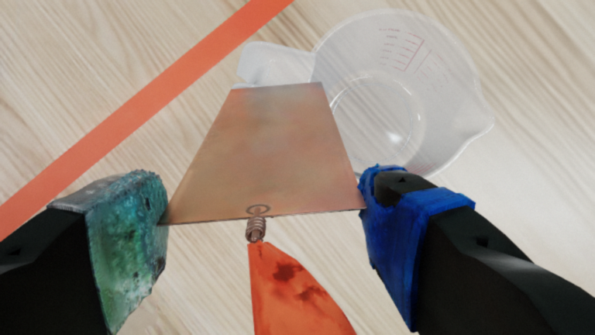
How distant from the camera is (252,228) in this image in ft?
0.324

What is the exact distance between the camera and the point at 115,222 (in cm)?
9.7

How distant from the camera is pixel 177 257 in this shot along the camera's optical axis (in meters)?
0.351

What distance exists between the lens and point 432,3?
1.175 feet

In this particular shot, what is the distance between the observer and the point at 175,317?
0.348 m

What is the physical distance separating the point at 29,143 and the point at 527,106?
34.6cm

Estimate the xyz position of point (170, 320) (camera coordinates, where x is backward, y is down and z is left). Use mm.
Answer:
(-348, 103, 86)

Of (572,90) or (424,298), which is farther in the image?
(572,90)

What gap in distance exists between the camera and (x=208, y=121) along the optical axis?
0.357m

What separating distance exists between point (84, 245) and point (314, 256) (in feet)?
0.868

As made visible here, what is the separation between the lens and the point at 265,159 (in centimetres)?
14.3

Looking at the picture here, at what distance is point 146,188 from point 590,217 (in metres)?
0.330

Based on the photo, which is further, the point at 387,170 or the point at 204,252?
the point at 204,252

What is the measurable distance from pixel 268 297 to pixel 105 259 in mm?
34

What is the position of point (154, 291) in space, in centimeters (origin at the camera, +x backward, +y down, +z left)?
(-35.0, 8.5, 9.7)

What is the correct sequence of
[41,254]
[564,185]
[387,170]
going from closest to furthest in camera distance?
[41,254] < [387,170] < [564,185]

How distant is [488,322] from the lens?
2.89 inches

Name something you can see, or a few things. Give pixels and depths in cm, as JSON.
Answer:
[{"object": "metal sheet", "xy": [248, 140], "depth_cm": 16.2}]
